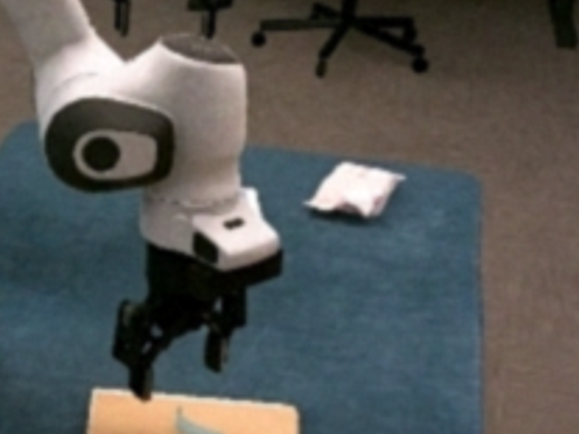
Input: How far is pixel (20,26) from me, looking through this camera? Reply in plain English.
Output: Roughly 1.21 m.
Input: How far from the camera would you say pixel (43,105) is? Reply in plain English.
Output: Approximately 1.18 m.
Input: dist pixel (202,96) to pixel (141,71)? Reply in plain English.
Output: Roughly 0.06 m in a straight line.
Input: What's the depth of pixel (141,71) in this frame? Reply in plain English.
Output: It's roughly 1.15 m from the lens.
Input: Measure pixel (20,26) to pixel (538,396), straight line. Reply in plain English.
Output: approx 2.03 m
